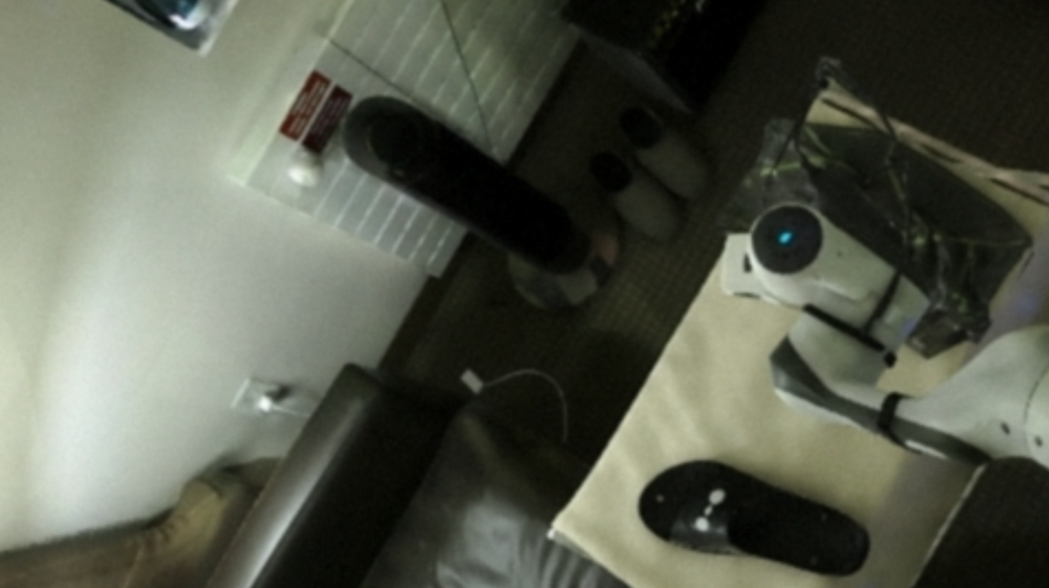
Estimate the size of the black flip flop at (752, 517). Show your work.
Actual size ≈ 30.0 cm
Edges: (643, 490), (869, 547)
Size in pixels = sqrt((869 - 643)^2 + (547 - 490)^2) = 233 px
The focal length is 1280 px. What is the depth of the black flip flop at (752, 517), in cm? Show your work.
Depth = focal length * actual size / size in pixels = 1280 * 30.0 / 233 = 164.8 cm
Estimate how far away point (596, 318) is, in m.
2.94
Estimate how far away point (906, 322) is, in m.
1.22
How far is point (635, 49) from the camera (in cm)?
259.5
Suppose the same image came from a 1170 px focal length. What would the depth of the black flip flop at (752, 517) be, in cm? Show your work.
Depth = focal length * actual size / size in pixels = 1170 * 30.0 / 233 = 150.6 cm
